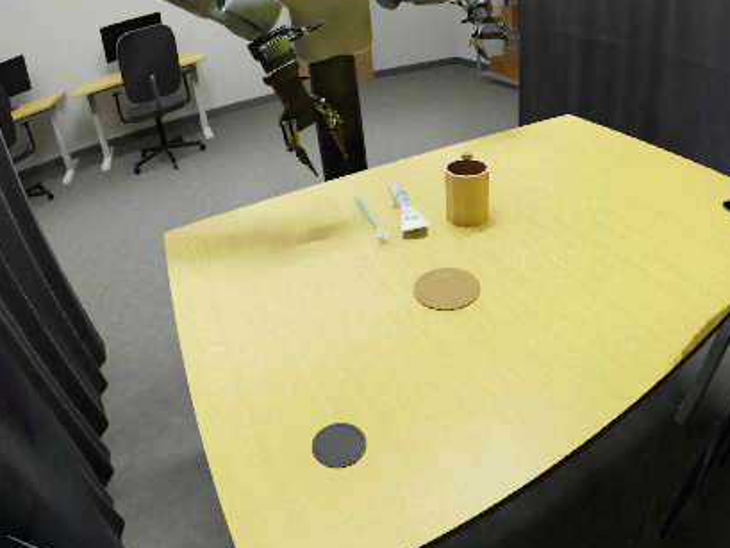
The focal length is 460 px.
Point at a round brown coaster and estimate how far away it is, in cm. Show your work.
Pixel: (445, 286)
Opposite edges: (414, 289), (480, 289)
Size in the image = 480 − 414 = 66 px
Real size ≈ 9.9 cm
Distance = focal length × real size ÷ size in the image = 460 × 9.9 ÷ 66 = 69.0 cm
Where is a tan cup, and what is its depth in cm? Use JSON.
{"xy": [464, 202], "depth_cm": 81.2}
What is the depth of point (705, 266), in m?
0.658
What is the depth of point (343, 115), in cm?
118.4
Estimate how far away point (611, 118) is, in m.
1.886
